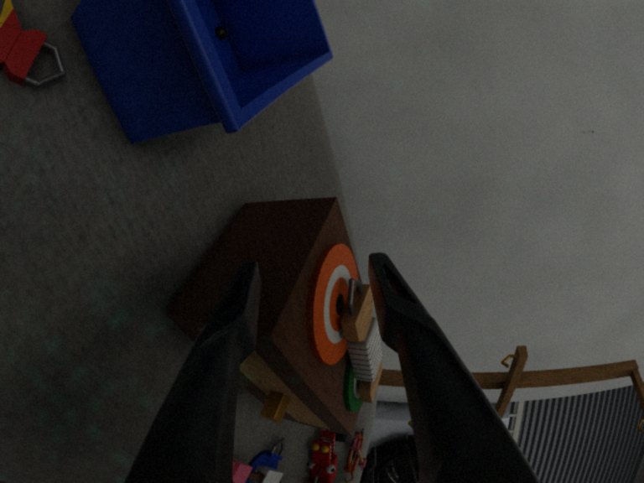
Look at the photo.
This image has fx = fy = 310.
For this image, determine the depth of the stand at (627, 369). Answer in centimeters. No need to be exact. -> The stand at (627, 369) lies at roughly 21 cm from the camera.
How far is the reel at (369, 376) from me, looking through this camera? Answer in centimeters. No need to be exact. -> The depth of the reel at (369, 376) is 17 cm.
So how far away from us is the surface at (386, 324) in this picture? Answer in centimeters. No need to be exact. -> The estimated depth of the surface at (386, 324) from the camera is 8 cm.
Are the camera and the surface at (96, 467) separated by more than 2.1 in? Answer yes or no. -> Yes.
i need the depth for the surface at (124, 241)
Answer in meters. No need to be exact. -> The distance from the camera to the surface at (124, 241) is 0.11 m.
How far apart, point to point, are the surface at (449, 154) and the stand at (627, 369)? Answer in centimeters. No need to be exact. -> The stand at (627, 369) lies at a distance from the surface at (449, 154) of about 48 cm.
